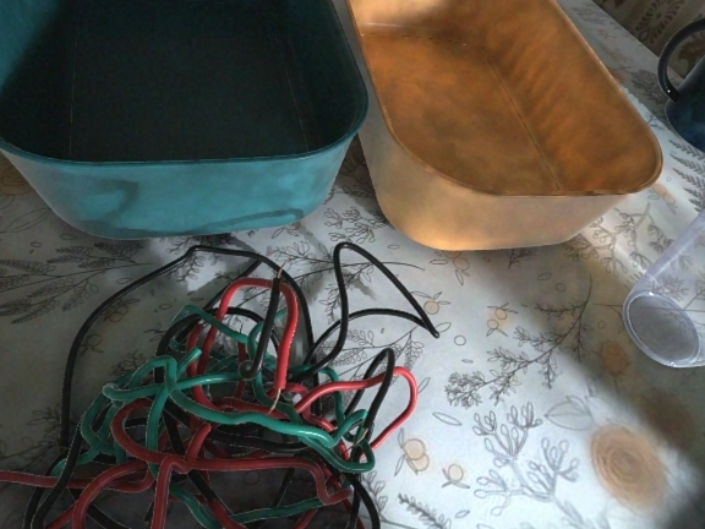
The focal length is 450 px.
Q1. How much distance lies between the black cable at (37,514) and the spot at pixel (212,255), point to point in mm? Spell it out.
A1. one hundred twenty-four millimetres

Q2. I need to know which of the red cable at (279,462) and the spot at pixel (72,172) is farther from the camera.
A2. the spot at pixel (72,172)

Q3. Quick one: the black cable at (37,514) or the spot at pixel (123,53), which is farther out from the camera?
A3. the spot at pixel (123,53)

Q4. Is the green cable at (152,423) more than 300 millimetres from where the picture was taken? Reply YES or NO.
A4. NO

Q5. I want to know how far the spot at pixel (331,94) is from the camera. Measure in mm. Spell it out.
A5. two hundred fifty-nine millimetres

